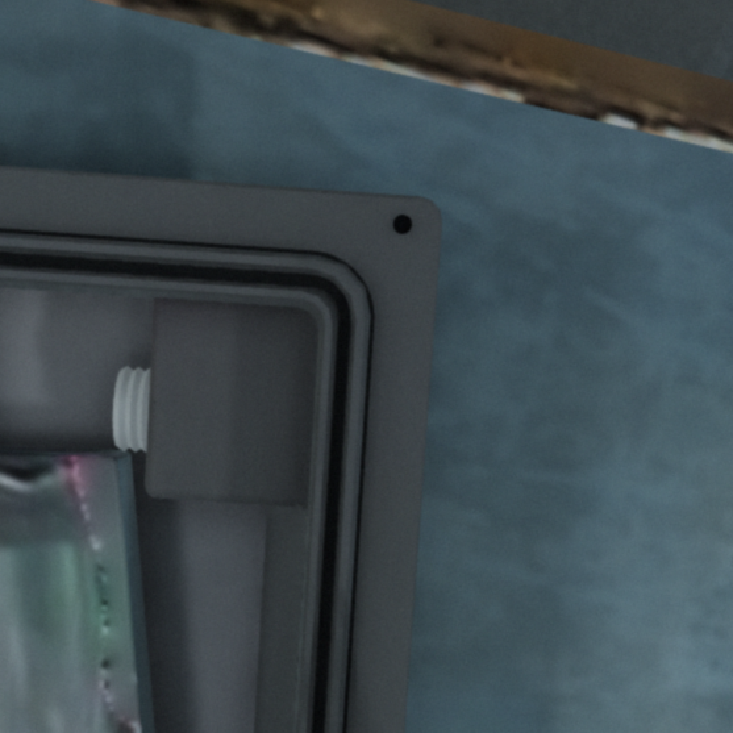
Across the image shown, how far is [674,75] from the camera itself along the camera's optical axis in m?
0.234

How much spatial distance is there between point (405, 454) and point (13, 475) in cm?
5.8

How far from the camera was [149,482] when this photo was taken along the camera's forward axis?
18.9 centimetres

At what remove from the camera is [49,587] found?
0.199 metres

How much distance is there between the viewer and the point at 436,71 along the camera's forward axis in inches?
8.96

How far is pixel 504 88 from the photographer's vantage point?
23.0 centimetres

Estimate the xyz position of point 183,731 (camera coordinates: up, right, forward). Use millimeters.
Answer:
(-55, -28, 211)

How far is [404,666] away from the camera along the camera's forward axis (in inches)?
7.05

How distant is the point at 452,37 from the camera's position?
0.228 metres

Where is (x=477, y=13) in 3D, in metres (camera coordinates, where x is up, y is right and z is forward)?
(0.181, 0.057, 0.758)

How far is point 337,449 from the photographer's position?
0.178 meters

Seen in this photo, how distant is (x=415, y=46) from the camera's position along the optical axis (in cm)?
22.7

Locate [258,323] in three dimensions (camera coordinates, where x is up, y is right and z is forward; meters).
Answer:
(0.006, -0.014, 0.188)

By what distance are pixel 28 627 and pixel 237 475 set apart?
3.9 centimetres
